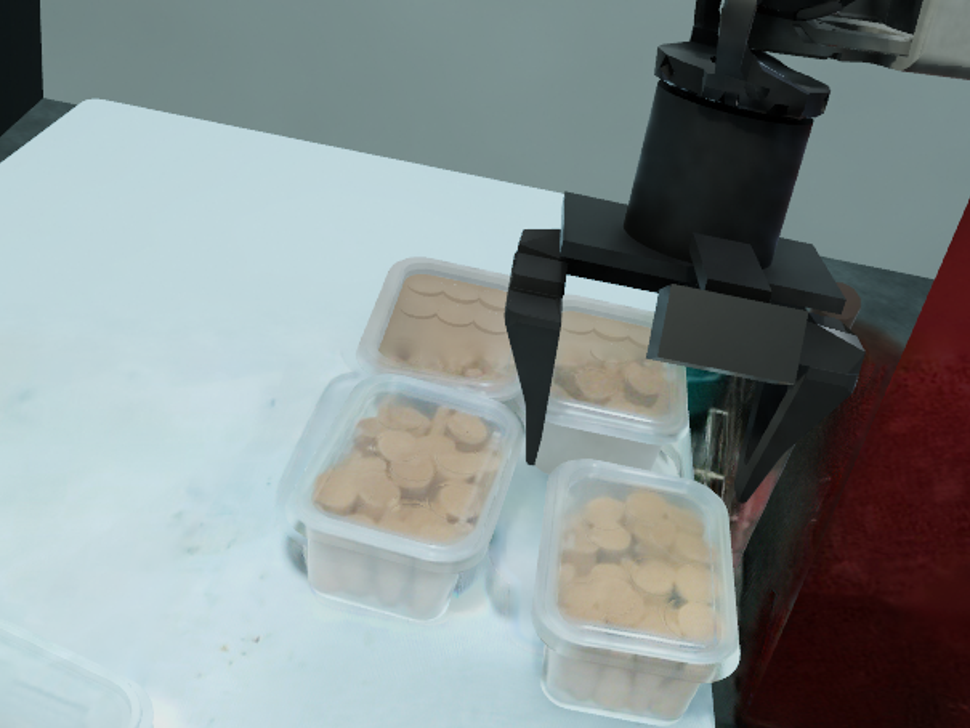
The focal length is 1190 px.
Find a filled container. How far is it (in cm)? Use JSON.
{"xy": [602, 571], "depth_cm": 46.8}
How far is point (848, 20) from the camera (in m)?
0.452
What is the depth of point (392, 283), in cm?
60.9
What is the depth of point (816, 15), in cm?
37.8
